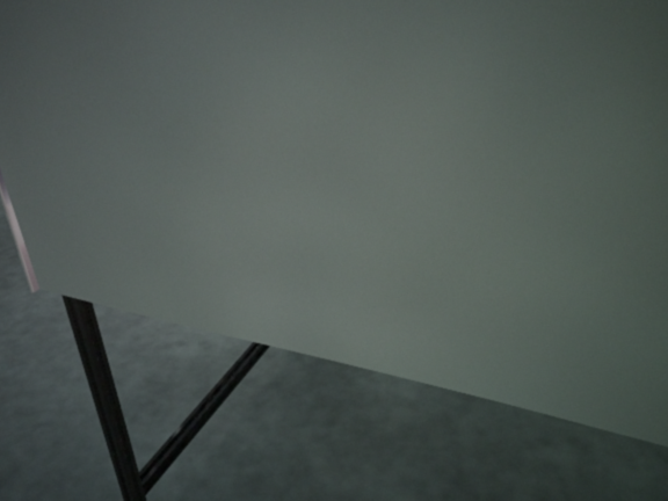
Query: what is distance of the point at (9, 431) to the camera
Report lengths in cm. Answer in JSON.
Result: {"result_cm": 163}
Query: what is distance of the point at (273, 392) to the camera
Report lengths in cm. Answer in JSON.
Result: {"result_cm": 173}
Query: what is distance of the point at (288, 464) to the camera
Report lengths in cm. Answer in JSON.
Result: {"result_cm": 151}
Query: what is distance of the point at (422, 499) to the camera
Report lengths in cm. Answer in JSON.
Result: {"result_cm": 141}
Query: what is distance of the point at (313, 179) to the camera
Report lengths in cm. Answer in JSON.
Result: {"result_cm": 68}
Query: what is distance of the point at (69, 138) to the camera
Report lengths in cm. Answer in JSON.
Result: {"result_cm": 79}
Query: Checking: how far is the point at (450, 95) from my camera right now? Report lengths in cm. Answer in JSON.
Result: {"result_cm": 57}
